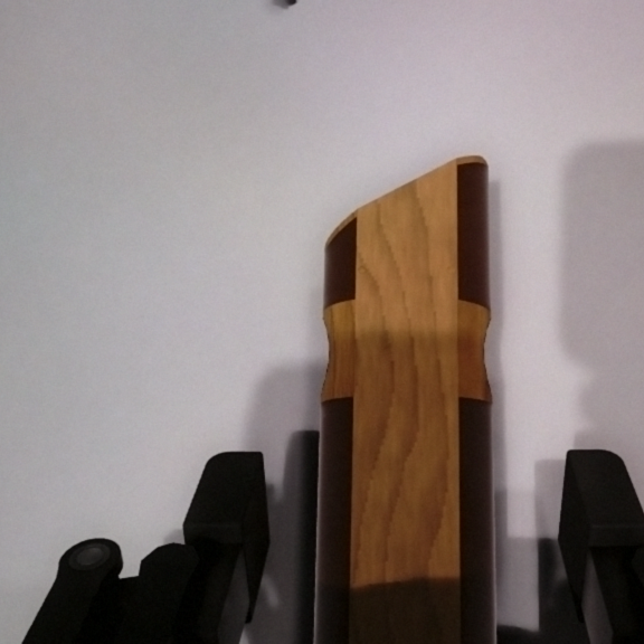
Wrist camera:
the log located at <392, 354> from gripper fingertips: 23 mm
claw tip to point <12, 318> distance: 95 mm
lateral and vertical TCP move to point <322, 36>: 20 mm left, 61 mm up
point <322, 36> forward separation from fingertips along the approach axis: 81 mm
